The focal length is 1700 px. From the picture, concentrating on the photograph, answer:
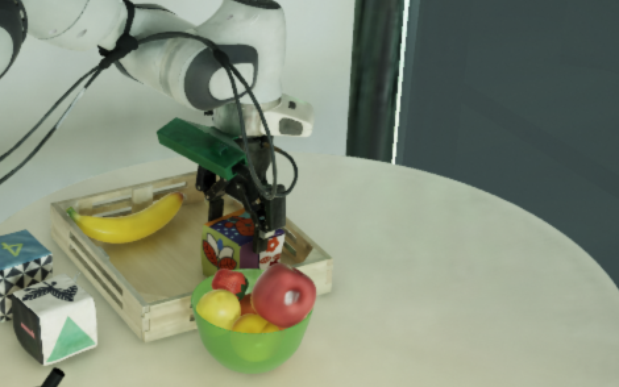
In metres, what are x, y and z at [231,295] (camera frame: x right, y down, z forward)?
(-0.097, 0.127, 2.113)

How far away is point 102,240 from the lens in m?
2.355

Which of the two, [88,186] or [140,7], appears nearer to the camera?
[140,7]

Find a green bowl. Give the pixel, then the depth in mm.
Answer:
(233, 357), 2085 mm

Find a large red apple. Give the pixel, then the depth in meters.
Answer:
(290, 292), 2.071 meters

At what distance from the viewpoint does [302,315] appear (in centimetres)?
208.8

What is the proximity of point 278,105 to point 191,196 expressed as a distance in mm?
359

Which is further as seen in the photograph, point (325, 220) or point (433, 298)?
point (325, 220)

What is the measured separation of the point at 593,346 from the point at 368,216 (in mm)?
432

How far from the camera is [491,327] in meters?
2.255

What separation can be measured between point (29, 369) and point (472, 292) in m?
0.615

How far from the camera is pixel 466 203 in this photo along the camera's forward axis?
2.555 m

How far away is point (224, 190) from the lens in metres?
2.262

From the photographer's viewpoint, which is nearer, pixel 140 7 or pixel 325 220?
pixel 140 7

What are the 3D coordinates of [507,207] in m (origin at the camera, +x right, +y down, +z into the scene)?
(0.298, 0.021, 2.551)

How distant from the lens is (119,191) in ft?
7.931

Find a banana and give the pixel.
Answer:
(169, 203)

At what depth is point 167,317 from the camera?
2.179 meters

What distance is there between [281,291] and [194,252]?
1.085 feet

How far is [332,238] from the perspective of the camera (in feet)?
8.000
